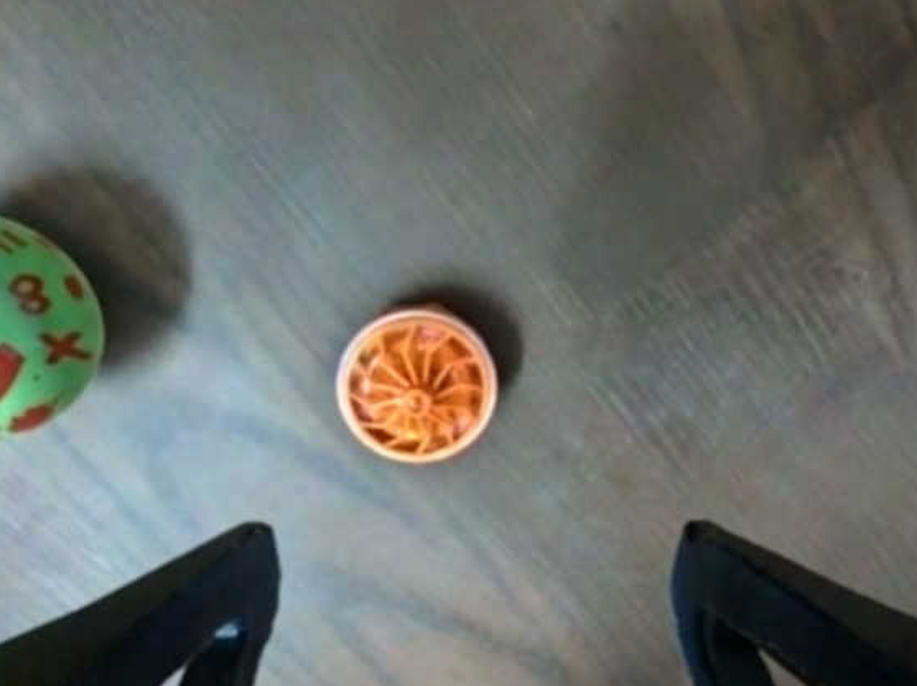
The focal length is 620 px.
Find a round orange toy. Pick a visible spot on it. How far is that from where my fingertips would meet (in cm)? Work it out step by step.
Where the fingertips would meet: pixel (474, 558), depth ≈ 9.7 cm
Round orange toy: pixel (425, 380), depth ≈ 19.0 cm
Ahead = object depth − fingertip depth = 19.0 − 9.7 = 9.3 cm
Right of the fingertips ≈ -1.2 cm
Down from the fingertips ≈ -2.9 cm
Distance = √(ahead² + right² + down²) = √(9.3² + (-1.2)² + (-2.9)²) = 9.8 cm
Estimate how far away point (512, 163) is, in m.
0.200
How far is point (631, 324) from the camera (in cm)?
21.9
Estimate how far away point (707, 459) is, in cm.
23.7
